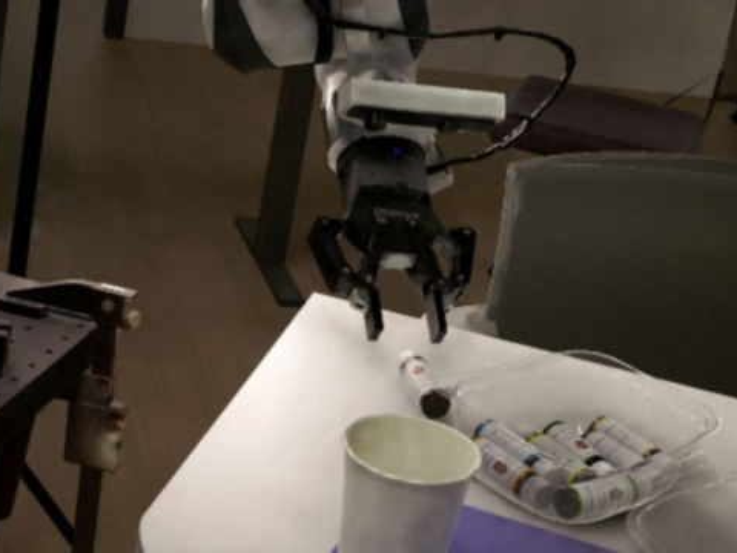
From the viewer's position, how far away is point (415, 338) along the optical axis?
1.671 m

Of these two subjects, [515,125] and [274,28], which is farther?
[515,125]

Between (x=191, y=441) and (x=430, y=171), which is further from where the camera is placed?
(x=191, y=441)

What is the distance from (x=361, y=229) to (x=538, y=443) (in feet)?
0.840

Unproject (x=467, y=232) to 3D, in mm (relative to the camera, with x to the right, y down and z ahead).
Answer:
(81, -36, 1640)

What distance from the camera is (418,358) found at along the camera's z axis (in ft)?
5.149

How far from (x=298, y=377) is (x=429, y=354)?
13.9 centimetres

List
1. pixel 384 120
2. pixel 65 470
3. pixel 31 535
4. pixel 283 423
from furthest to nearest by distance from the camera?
pixel 65 470 → pixel 31 535 → pixel 384 120 → pixel 283 423

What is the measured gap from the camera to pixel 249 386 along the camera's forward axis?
4.997ft

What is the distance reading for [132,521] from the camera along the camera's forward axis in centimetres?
281.5

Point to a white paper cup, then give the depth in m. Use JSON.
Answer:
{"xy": [423, 467], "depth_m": 1.261}

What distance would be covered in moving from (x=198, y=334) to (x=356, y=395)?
1.953m

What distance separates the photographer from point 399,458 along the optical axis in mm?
1261

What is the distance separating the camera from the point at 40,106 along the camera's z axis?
7.421ft

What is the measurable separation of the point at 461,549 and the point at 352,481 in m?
0.166

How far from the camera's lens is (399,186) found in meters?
1.631

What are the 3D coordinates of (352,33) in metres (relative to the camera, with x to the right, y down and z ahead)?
(-0.013, -0.198, 1.621)

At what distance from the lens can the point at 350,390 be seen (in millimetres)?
1549
